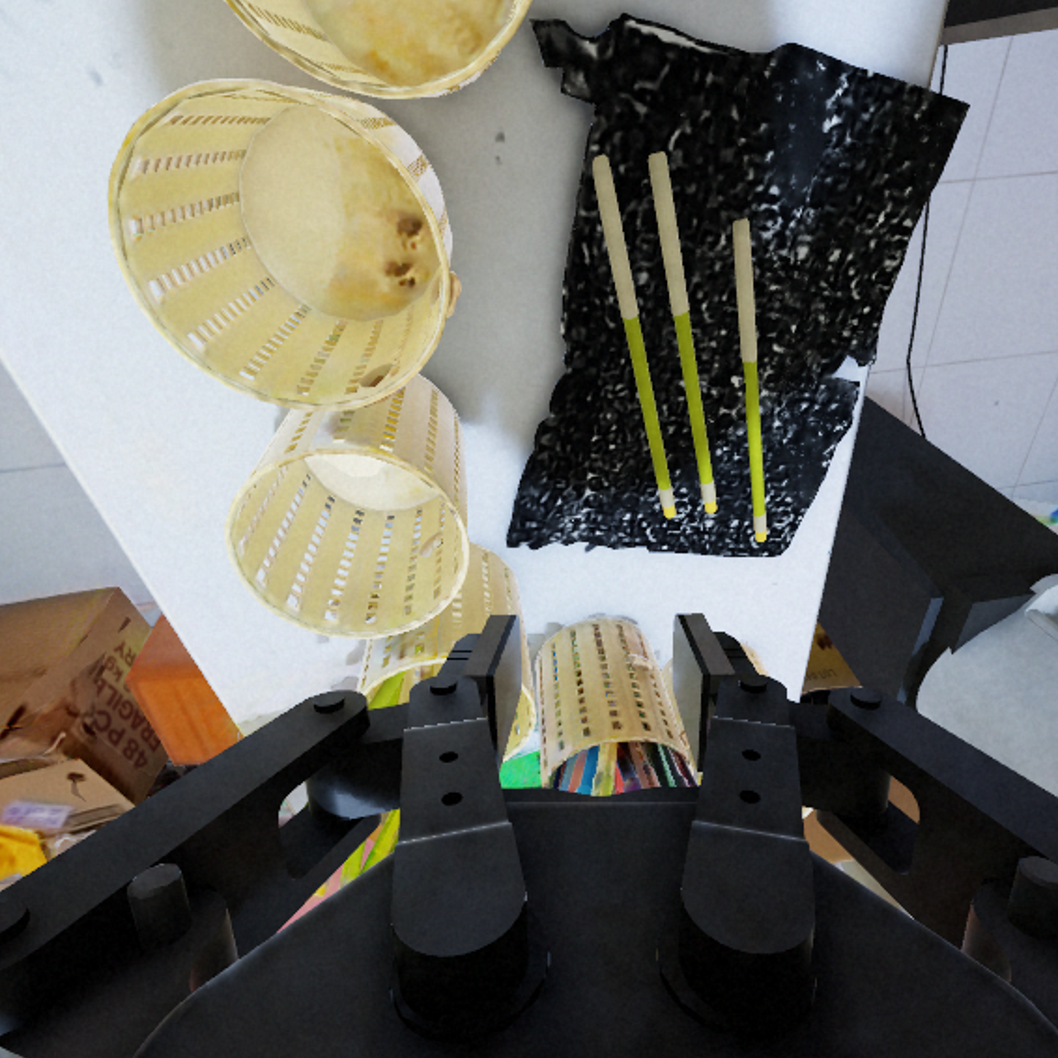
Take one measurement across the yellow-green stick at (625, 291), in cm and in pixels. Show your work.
Actual span ~ 17.3 cm
Opposite edges: (598, 155), (670, 517)
Apparent span = sqrt((670 - 598)**2 + (517 - 155)**2) = 369 px
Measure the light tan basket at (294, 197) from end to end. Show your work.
Actual span ~ 8.3 cm
Opposite edges: (250, 398), (314, 91)
Apparent span = sqrt((314 - 250)**2 + (398 - 91)**2) = 314 px
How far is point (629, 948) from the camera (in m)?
0.061
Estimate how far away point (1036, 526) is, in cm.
50.2
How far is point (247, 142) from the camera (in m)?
0.221
